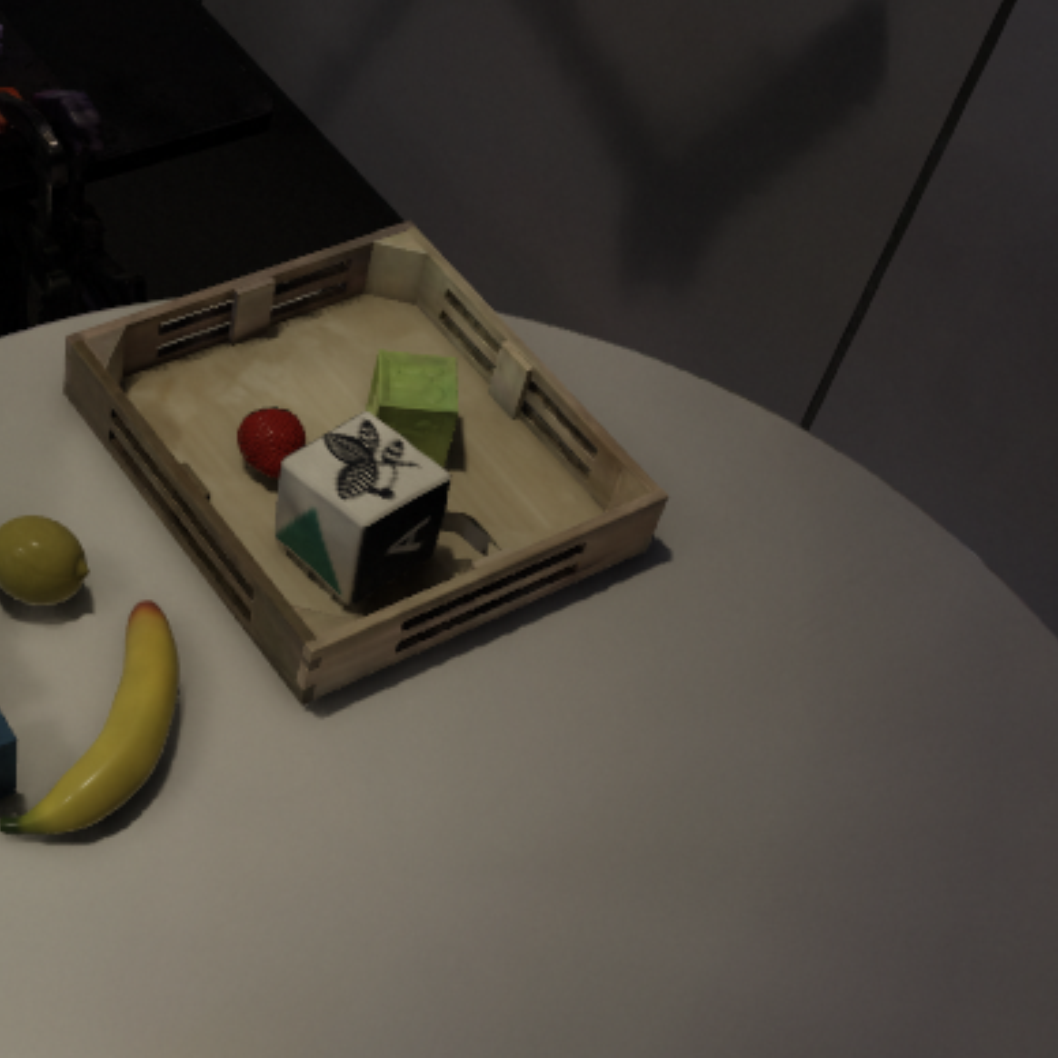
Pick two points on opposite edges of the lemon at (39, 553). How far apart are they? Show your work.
Physical size ≈ 5.5 cm
Edge pixels: (39, 515), (39, 605)
Size in the image = 605 - 515 = 90 px
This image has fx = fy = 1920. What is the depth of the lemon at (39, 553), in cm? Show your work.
Distance from the camera = focal length · physical size / size in the image = 1920 · 5.5 / 90 = 117.3 cm
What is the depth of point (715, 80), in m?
2.01
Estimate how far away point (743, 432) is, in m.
1.37
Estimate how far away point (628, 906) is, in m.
1.12
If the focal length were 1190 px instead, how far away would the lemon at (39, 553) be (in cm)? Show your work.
Distance from the camera = focal length · physical size / size in the image = 1190 · 5.5 / 90 = 72.7 cm
